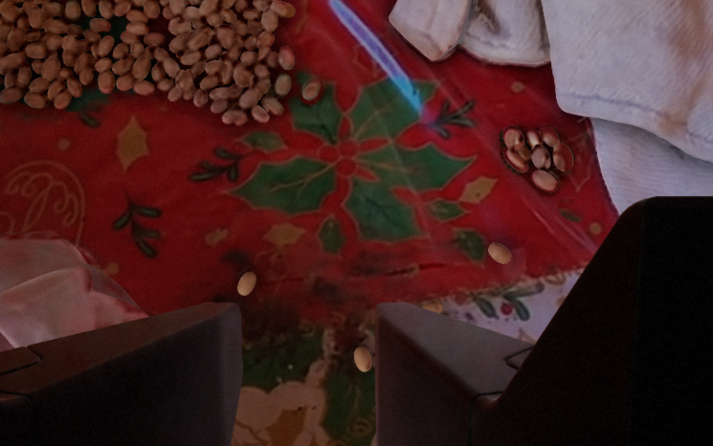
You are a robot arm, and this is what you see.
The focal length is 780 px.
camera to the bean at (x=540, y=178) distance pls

about 306 millimeters

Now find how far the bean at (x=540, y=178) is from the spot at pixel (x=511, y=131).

about 22 millimeters

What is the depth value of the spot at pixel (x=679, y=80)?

about 303 millimeters

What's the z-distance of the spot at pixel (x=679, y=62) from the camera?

about 305 millimeters

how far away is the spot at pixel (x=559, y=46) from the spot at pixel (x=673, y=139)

about 57 millimeters

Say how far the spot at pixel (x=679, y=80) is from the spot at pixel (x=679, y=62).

about 8 millimeters

